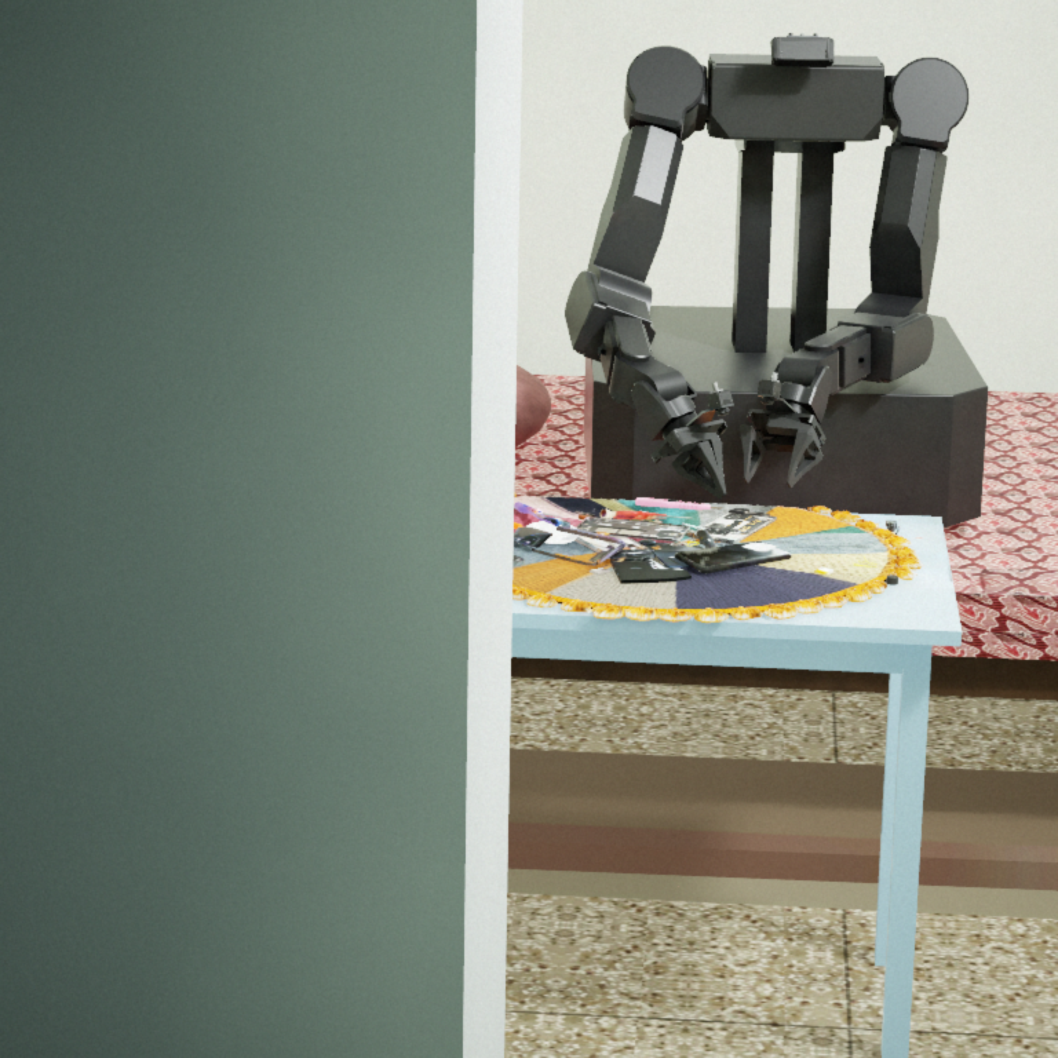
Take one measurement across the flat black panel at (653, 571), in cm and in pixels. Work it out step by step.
Actual size ≈ 9.8 cm
Opposite edges: (614, 571), (687, 571)
Size in pixels = 687 - 614 = 73 px
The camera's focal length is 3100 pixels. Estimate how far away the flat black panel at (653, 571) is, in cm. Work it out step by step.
Depth = focal length * actual size / size in pixels = 3100 * 9.8 / 73 = 416.2 cm
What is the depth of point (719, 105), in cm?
470.8
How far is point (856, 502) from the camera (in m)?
4.74
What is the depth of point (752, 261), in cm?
490.3
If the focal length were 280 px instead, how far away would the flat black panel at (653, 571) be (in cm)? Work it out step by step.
Depth = focal length * actual size / size in pixels = 280 * 9.8 / 73 = 37.6 cm
